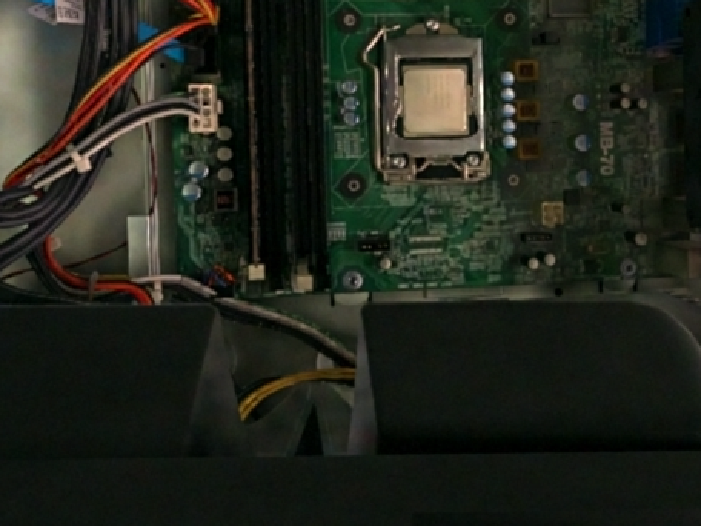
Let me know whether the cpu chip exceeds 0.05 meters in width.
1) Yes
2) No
2
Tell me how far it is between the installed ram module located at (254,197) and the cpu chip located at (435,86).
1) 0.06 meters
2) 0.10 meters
2
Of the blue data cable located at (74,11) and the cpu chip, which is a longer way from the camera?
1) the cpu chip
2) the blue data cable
1
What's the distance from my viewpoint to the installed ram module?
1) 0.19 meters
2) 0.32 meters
2
